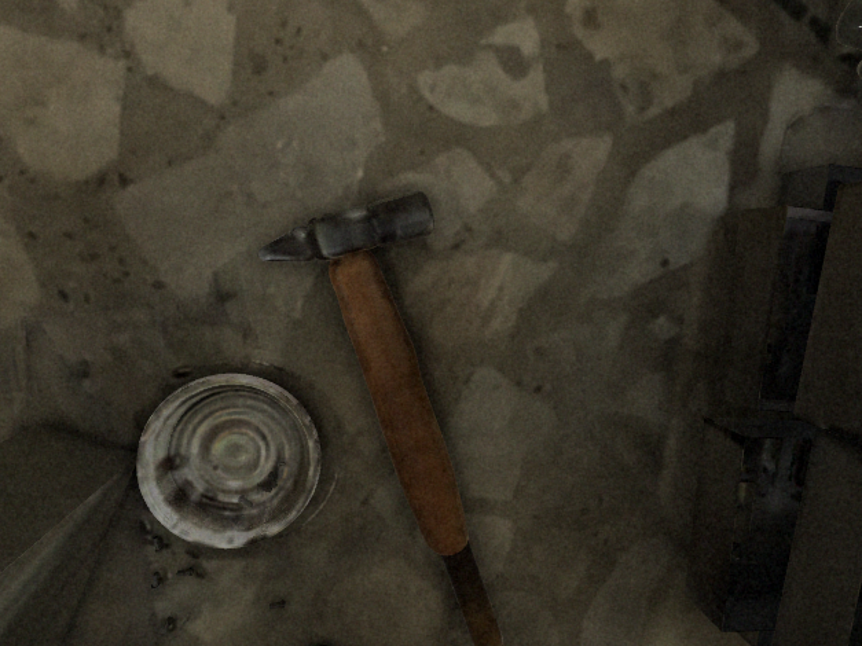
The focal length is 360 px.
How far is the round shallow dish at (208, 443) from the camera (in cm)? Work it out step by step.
True size ≈ 12.6 cm
Edge pixels: (136, 461), (321, 461)
Size in the image = 321 - 136 = 185 px
Distance = focal length * true size / size in the image = 360 * 12.6 / 185 = 24.5 cm
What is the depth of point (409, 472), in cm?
24.4
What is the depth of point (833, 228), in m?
0.199
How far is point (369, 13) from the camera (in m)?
0.259
